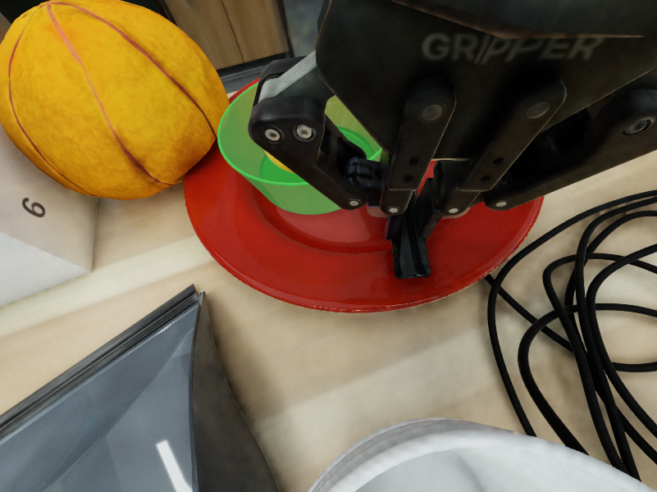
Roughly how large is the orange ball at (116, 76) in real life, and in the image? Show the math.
True span ≈ 12.3 cm
Edge pixels: (48, 175), (160, 15)
Span in pixels = √((160 - 48)² + (175 - 15)²) = 195 px
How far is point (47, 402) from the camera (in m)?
0.145
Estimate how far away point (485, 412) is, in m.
0.131
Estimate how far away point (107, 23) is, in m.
0.146
